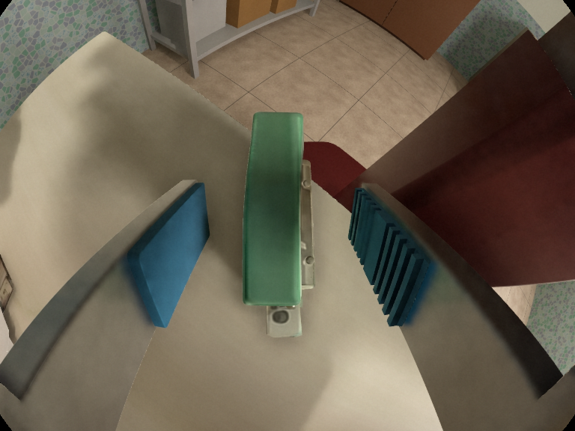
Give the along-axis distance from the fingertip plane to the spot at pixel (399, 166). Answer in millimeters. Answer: 121 millimeters ahead.
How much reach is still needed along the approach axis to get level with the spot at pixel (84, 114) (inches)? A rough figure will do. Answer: 2 inches or so.
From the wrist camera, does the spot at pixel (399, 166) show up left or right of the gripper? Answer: Right, judging by the image.
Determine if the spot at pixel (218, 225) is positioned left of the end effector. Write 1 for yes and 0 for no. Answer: 1
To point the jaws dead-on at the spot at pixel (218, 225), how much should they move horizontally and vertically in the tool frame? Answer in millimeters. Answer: Shift 30 millimeters left and 18 millimeters down.
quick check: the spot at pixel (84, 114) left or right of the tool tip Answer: The spot at pixel (84, 114)? left.
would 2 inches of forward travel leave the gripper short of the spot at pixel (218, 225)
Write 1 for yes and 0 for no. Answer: 0
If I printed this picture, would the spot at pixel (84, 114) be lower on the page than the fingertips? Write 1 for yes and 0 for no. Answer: 0.
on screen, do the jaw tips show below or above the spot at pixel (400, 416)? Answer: In the picture, the jaw tips are above the spot at pixel (400, 416).
